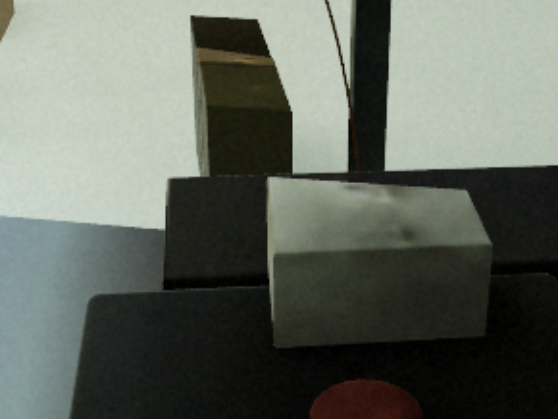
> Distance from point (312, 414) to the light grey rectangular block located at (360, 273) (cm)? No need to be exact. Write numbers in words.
nine centimetres
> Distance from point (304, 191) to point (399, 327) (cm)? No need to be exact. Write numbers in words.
nine centimetres
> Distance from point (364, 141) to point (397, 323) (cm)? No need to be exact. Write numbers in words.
one hundred eight centimetres
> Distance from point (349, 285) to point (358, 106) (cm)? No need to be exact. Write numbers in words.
one hundred seven centimetres
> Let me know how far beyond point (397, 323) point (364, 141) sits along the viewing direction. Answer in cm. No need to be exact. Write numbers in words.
one hundred six centimetres
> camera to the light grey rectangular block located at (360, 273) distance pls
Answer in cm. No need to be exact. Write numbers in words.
fifty-three centimetres
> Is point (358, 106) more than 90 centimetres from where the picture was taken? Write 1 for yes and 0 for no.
1
